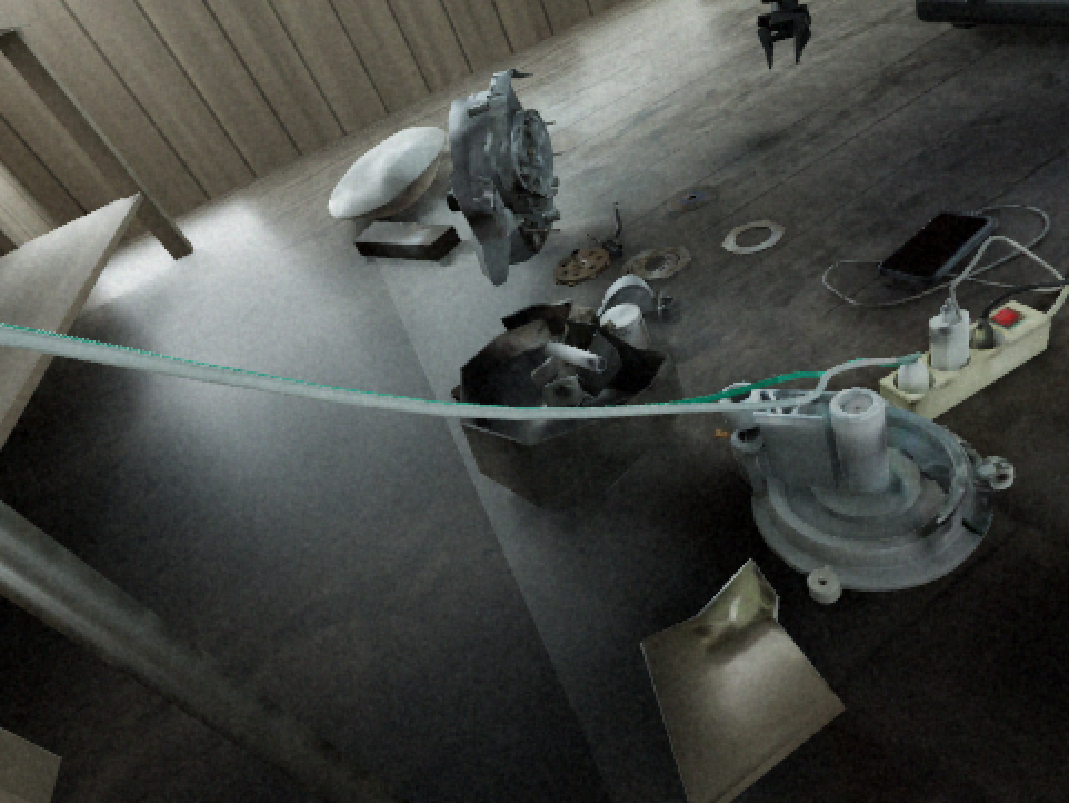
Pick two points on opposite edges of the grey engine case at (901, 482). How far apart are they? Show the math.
Real span ≈ 21.4 cm
Endpoints: (753, 512), (1008, 461)
Apparent span = sqrt((1008 - 753)^2 + (512 - 461)^2) = 260 px
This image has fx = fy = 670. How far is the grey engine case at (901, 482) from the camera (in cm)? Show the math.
Depth = focal length * real span / apparent span = 670 * 21.4 / 260 = 55.1 cm
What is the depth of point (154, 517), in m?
1.035
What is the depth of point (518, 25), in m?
2.869
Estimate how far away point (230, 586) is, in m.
0.853
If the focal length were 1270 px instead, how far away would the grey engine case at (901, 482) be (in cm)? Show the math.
Depth = focal length * real span / apparent span = 1270 * 21.4 / 260 = 104.5 cm
